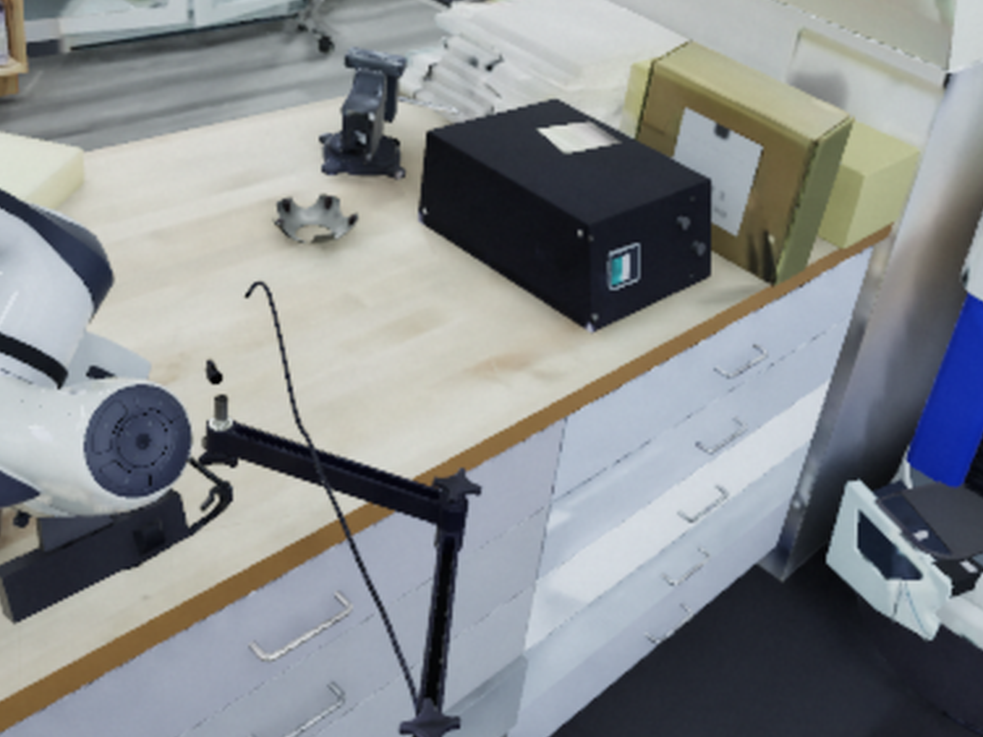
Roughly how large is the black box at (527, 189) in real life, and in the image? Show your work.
Actual size ≈ 43.3 cm
Edge pixels: (426, 135), (699, 282)
Size in the image = √((699 − 426)² + (282 − 135)²) = 310 px
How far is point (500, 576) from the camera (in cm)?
145.6
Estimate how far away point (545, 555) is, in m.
1.525
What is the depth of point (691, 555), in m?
1.952
